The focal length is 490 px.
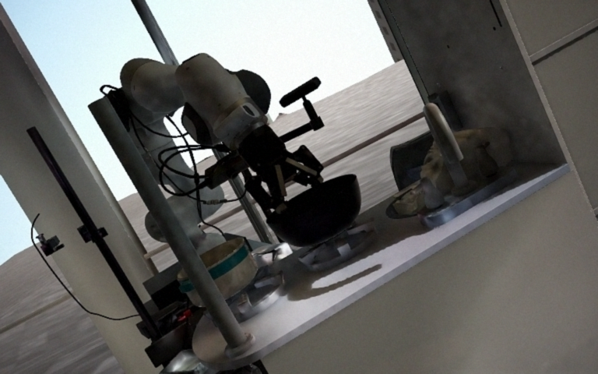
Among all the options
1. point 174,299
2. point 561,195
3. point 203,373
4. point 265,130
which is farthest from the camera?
point 174,299

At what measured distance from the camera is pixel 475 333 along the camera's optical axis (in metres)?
0.668

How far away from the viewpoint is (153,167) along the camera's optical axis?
1318 mm

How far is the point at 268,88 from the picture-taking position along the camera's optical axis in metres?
0.972

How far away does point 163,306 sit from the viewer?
195.1 centimetres

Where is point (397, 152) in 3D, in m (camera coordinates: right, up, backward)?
(0.511, 0.180, -2.534)

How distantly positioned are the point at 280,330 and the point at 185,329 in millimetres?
942

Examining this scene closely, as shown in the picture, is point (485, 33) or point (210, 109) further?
point (210, 109)

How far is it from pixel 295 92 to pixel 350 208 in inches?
34.65

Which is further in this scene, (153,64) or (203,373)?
(203,373)

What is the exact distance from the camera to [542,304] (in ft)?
2.254

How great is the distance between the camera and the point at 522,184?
0.687 m

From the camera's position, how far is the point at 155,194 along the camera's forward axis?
1.929ft

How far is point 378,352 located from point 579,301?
1.013ft

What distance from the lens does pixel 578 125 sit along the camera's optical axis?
0.691 meters

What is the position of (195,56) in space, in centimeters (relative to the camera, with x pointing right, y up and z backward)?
(-18.2, 22.8, -85.4)

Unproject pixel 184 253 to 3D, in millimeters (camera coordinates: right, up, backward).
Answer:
(-141, -82, -600)

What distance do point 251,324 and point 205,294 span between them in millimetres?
113

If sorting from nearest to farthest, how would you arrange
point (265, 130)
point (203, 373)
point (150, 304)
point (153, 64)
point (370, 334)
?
point (370, 334)
point (265, 130)
point (153, 64)
point (203, 373)
point (150, 304)

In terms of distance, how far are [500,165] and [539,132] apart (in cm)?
9.1

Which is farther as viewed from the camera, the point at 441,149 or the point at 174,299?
the point at 174,299

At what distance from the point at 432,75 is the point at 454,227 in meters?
0.346

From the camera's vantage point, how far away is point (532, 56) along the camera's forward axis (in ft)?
2.178
